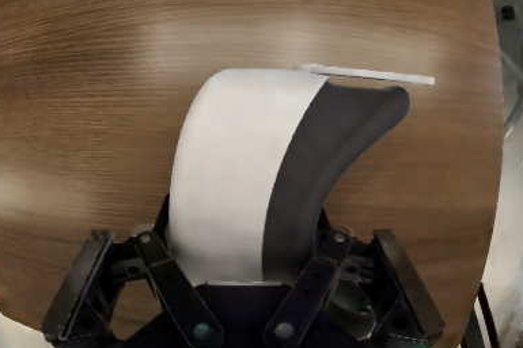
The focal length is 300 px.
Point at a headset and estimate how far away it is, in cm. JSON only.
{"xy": [311, 128], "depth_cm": 13.4}
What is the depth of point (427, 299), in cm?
8.6
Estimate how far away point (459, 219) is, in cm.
23.7
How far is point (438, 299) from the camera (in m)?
0.243
